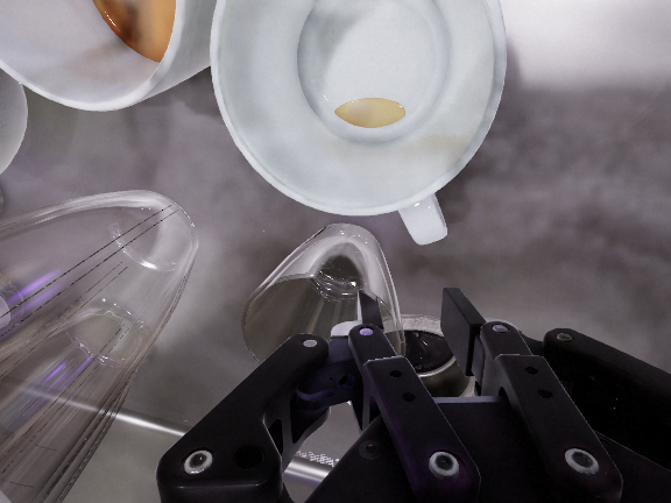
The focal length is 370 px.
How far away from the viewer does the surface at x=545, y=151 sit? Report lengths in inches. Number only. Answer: 7.0
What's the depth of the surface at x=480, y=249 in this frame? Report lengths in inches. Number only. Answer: 8.4
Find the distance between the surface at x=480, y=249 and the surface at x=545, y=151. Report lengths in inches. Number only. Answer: 2.5
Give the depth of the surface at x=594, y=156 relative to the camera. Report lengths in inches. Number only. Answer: 6.8
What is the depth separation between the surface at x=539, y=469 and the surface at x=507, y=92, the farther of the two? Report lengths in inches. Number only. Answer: 3.9
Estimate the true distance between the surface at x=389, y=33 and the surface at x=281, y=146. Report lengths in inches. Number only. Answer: 2.8
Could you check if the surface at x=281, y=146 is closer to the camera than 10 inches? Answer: Yep.
